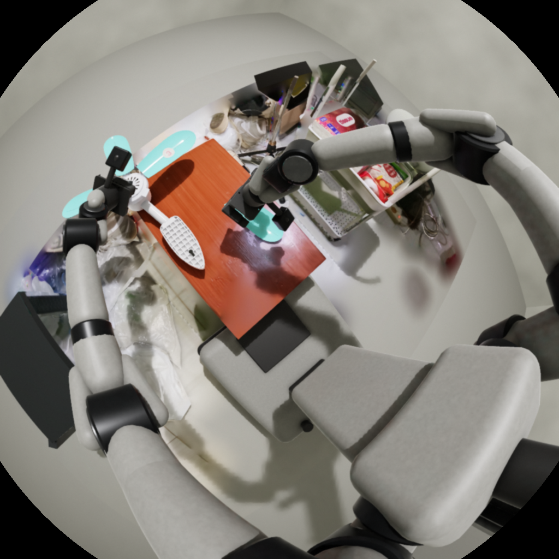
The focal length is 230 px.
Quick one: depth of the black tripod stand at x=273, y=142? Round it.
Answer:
89 cm
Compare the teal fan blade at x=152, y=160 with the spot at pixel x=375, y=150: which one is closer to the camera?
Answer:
the spot at pixel x=375, y=150
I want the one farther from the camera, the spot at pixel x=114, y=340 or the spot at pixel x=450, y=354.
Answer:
the spot at pixel x=114, y=340
